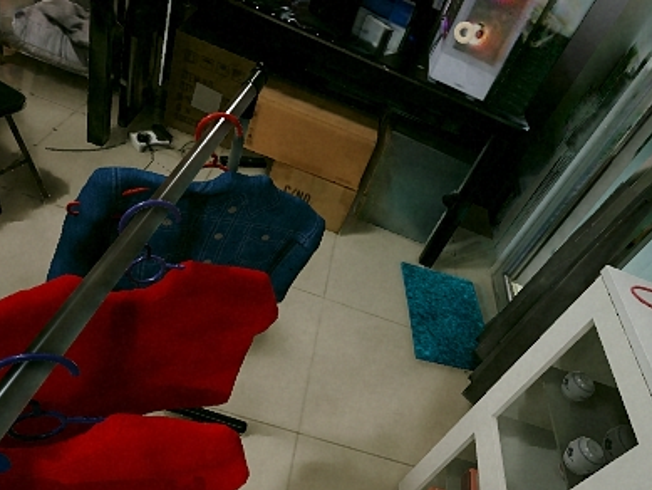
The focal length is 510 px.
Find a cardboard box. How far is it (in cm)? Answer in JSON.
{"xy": [300, 114], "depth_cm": 190.3}
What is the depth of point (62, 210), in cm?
175.8
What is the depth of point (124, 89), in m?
2.08
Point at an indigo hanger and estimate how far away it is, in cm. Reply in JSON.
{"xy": [64, 363], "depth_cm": 37.9}
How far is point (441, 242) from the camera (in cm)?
224.1
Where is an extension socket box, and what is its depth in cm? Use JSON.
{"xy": [161, 141], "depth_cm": 216.9}
